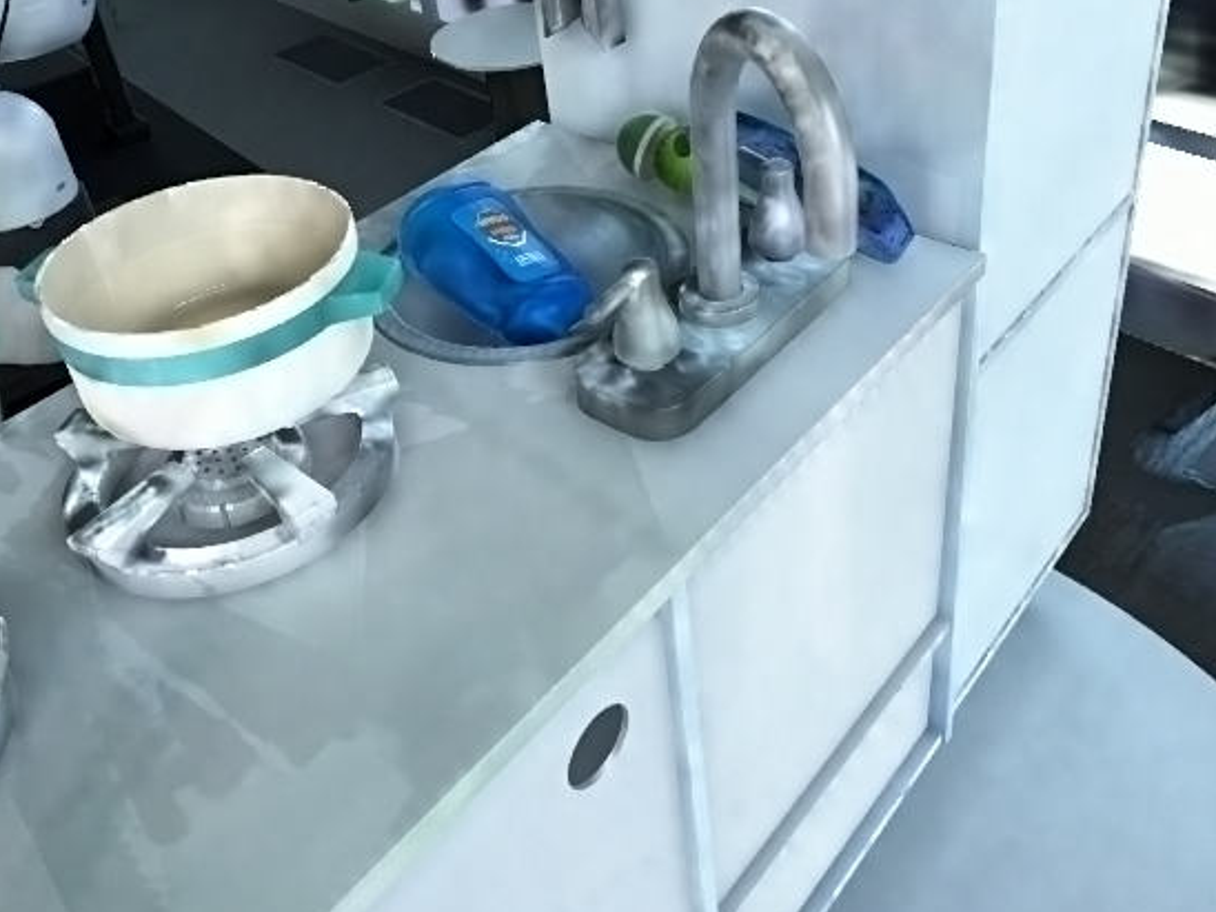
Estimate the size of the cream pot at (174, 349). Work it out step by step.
Physical size ≈ 12.0 cm
Edges: (77, 388), (354, 227)
Apparent size = sqrt((354 - 77)^2 + (388 - 227)^2) = 320 px
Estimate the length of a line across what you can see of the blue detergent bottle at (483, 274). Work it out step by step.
Physical size ≈ 5.9 cm
Edges: (452, 306), (532, 226)
Apparent size = sqrt((532 - 452)^2 + (306 - 226)^2) = 113 px
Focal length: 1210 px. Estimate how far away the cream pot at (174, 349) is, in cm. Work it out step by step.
Depth = focal length * physical size / apparent size = 1210 * 12.0 / 320 = 45.4 cm
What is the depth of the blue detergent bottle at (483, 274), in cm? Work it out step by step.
Depth = focal length * physical size / apparent size = 1210 * 5.9 / 113 = 63.2 cm
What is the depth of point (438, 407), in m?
0.526
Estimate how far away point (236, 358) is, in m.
0.448
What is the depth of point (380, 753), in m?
0.382
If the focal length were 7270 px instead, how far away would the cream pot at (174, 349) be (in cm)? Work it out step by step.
Depth = focal length * physical size / apparent size = 7270 * 12.0 / 320 = 272.6 cm
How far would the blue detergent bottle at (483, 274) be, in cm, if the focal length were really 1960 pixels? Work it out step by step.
Depth = focal length * physical size / apparent size = 1960 * 5.9 / 113 = 102.3 cm
